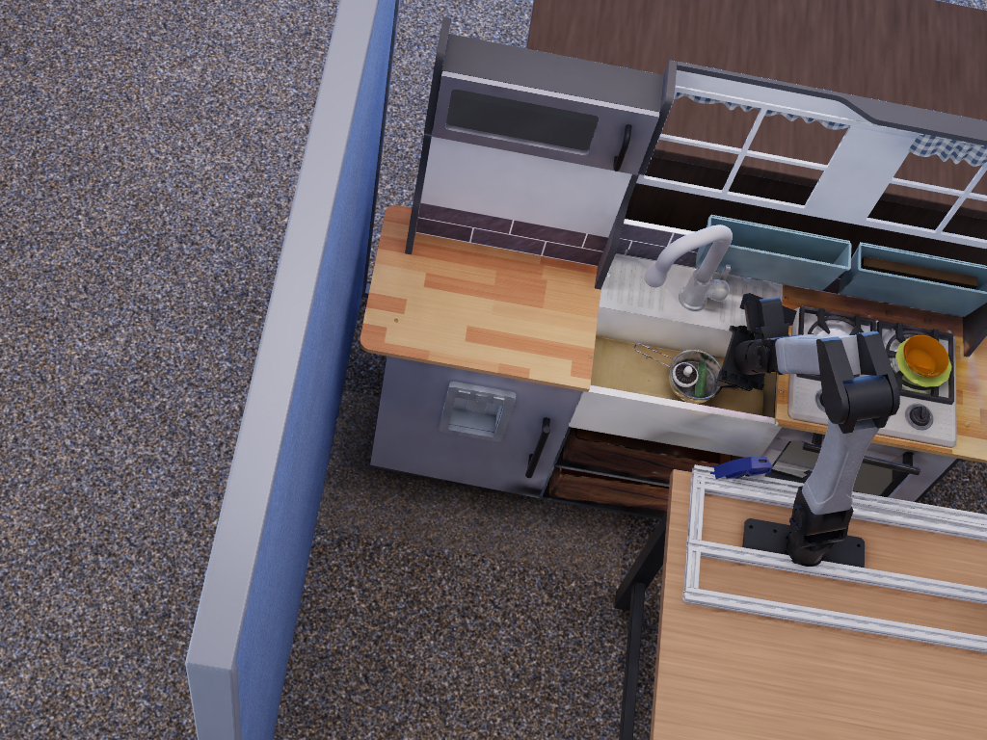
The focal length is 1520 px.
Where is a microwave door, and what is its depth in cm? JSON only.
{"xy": [513, 129], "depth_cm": 229.1}
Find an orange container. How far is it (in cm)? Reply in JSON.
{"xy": [925, 357], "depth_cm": 262.4}
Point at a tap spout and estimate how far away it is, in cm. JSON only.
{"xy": [668, 257], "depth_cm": 243.0}
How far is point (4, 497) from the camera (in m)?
2.885
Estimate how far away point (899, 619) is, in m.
2.441
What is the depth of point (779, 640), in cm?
239.7
